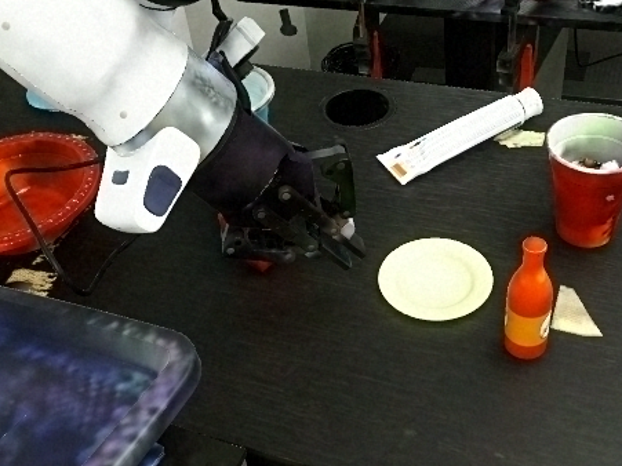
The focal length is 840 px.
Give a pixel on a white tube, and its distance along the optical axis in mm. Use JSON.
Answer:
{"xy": [505, 120], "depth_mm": 849}

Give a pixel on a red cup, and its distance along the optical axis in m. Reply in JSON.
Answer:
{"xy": [574, 214], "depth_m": 0.715}

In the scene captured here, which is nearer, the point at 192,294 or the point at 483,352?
the point at 483,352

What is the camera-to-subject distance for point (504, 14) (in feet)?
3.277

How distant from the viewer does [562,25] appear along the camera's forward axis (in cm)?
101.2

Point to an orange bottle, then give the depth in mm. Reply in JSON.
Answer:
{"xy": [537, 292], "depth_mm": 611}

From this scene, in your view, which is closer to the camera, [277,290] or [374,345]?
[374,345]

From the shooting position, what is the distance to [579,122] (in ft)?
2.367

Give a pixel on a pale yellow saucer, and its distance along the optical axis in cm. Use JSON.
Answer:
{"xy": [417, 266], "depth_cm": 74.2}

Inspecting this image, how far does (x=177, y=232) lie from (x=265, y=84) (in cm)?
16.7

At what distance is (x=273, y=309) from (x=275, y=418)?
0.111m

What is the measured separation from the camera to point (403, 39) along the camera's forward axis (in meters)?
2.478

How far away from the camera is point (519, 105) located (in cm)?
85.3

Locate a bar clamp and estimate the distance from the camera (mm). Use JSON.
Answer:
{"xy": [363, 51], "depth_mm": 1106}

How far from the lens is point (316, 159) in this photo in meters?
0.618

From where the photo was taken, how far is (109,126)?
534 millimetres

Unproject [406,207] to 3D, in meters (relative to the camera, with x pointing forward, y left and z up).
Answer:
(0.805, -0.091, 0.025)

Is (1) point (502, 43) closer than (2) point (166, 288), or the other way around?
(2) point (166, 288)

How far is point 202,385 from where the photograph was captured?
2.210 feet

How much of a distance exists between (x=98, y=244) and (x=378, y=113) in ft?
1.217

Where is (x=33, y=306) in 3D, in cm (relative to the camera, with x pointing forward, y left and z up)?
(58.2, 19.3, -5.1)

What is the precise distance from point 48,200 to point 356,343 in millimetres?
376
